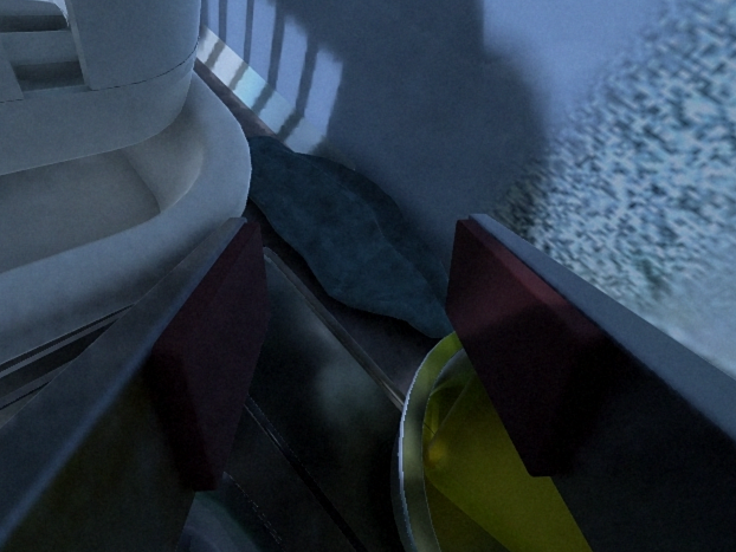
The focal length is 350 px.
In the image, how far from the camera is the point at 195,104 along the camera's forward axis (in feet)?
0.28

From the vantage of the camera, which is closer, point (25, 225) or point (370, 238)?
point (25, 225)

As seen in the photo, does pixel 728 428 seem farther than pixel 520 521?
No

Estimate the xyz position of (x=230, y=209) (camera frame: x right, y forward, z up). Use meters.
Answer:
(-0.030, 0.074, 0.015)

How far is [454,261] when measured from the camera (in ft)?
0.25

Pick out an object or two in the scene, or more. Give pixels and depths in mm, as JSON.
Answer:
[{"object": "dark blue cloth", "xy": [340, 205], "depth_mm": 143}]

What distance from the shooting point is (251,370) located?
6.3cm

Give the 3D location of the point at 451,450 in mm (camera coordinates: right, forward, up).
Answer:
(21, 94, -45)

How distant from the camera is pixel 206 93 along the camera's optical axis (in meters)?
0.09

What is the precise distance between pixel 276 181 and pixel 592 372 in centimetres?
12.9

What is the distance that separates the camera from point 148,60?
6.4 cm

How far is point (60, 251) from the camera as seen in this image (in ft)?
0.27

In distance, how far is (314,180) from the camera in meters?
0.14

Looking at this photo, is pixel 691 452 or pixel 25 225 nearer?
pixel 691 452

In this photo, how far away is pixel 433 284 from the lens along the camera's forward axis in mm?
145

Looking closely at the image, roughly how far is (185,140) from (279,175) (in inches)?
2.20

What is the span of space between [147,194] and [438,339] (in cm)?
11.3
